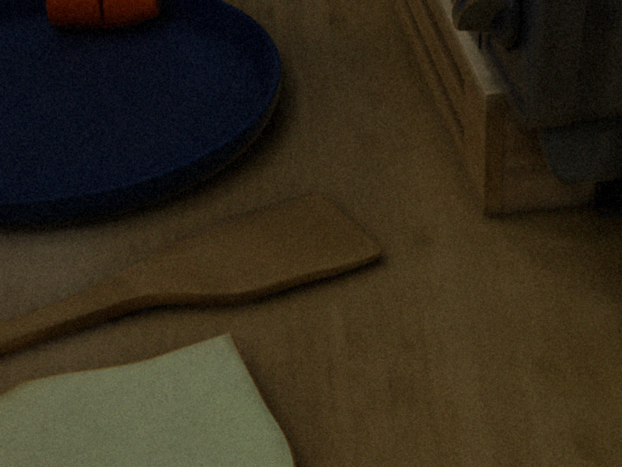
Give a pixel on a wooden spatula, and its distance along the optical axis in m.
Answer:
(292, 244), 0.803 m

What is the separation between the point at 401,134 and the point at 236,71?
0.360ft

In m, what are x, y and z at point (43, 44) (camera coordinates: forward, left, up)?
(0.992, 0.150, 0.105)

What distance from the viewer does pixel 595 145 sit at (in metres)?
0.771

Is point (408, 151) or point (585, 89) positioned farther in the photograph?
point (408, 151)

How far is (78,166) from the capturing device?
0.877m

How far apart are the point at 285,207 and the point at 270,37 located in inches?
5.86

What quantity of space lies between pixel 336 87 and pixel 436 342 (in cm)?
23.5

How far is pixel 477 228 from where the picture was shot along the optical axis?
82.3 centimetres

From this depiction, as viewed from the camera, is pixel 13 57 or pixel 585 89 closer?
pixel 585 89

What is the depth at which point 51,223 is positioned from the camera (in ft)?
2.723

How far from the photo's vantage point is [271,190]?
0.857 m

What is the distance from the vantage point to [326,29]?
39.47 inches

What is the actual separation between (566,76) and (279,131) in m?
0.205

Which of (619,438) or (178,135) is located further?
(178,135)

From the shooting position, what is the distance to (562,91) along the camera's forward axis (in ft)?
2.446

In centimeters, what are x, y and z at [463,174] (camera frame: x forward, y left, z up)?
(86.4, -7.4, 2.9)

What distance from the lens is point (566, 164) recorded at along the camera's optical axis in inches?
30.50
